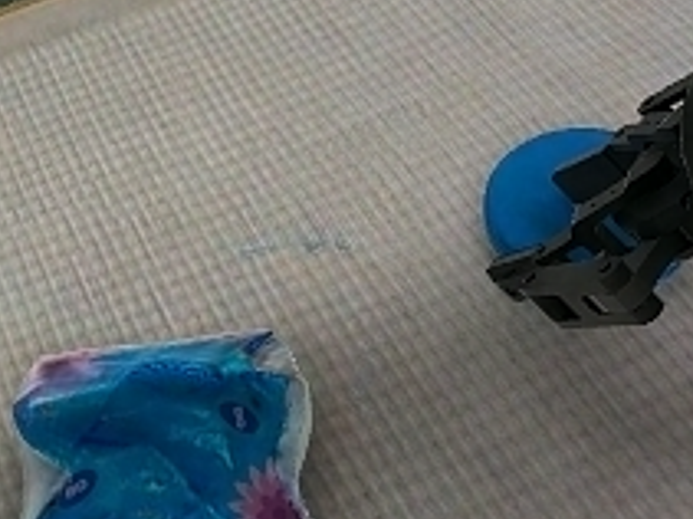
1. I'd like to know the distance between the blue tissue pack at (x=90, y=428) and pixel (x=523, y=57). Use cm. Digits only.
33.6
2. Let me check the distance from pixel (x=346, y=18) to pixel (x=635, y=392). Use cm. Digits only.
29.6
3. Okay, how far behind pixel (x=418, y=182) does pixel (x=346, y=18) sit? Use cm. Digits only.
7.8
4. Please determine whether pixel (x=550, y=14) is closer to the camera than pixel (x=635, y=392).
No
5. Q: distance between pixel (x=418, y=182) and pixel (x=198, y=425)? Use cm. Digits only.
19.9
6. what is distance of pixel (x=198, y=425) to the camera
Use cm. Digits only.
38.0
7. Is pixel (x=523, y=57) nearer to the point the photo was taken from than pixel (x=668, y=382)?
No
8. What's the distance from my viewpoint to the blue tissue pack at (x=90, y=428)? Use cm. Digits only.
39.1
